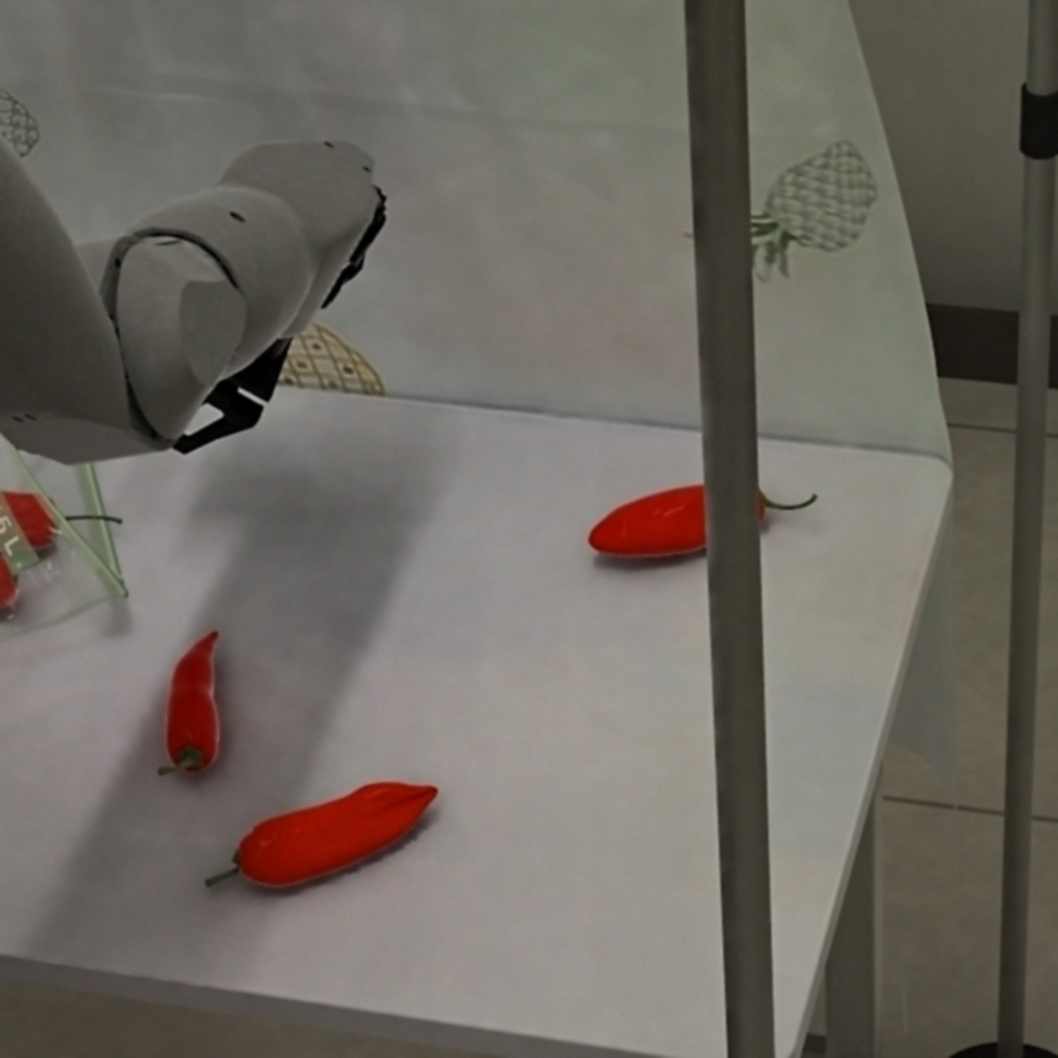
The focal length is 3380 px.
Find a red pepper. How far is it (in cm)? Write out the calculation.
Location: (637, 536)
Edge pixels: (643, 497), (652, 556)
Apparent span = sqrt((652 - 643)^2 + (556 - 497)^2) = 60 px
Real span: about 4.1 cm
Distance = focal length * real span / apparent span = 3380 * 4.1 / 60 = 231.0 cm
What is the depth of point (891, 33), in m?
3.519
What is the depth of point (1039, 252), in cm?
234.7
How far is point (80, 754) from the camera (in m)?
2.228
